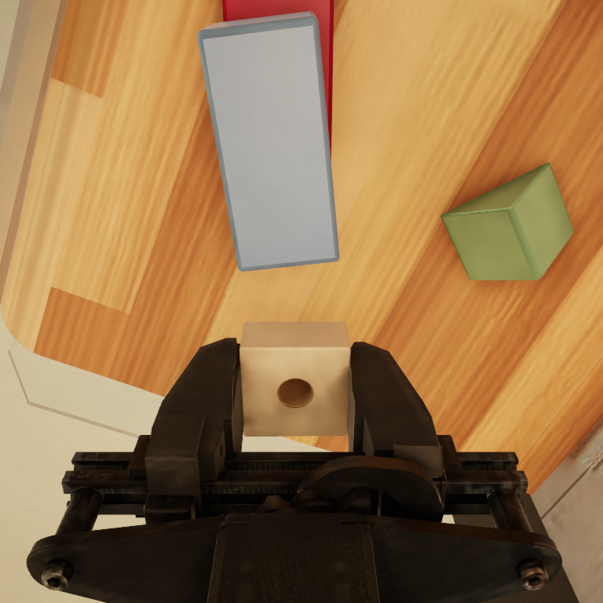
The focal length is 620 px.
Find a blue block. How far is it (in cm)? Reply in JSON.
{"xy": [289, 121], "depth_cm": 14.6}
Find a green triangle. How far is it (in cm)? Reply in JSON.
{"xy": [524, 221], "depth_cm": 20.0}
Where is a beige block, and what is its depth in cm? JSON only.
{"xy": [310, 354], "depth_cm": 16.1}
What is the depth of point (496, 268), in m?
0.216
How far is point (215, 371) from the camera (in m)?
0.155
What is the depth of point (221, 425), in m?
0.136
